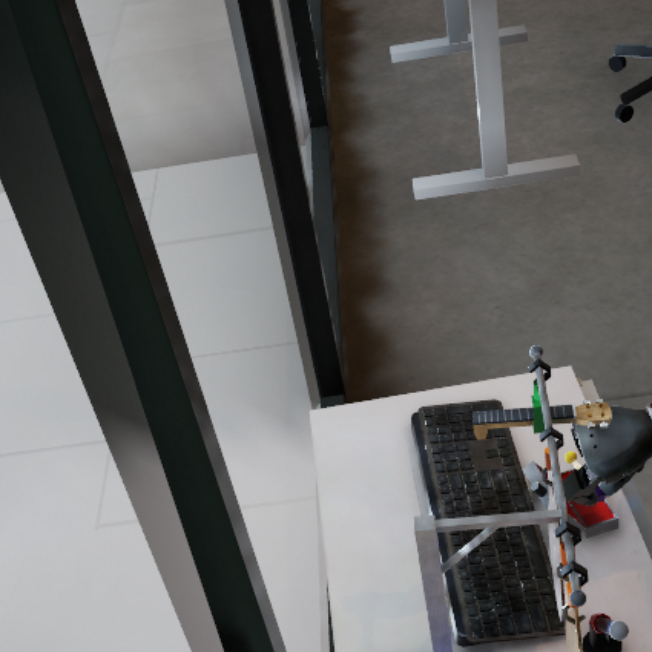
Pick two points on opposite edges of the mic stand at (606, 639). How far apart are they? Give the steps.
Physical span: about 4.3 cm
Opposite edges: (586, 634), (622, 643)
Span in pixels = sqrt((622 - 586)^2 + (643 - 634)^2) = 37 px
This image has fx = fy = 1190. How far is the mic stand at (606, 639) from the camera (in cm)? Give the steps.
Distance from the camera = focal length * physical span / span in pixels = 1190 * 4.3 / 37 = 138.3 cm
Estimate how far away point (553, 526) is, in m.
1.315
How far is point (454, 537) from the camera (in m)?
1.495
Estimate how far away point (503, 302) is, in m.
3.138
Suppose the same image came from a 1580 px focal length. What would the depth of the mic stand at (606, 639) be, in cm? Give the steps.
Distance from the camera = focal length * physical span / span in pixels = 1580 * 4.3 / 37 = 183.6 cm
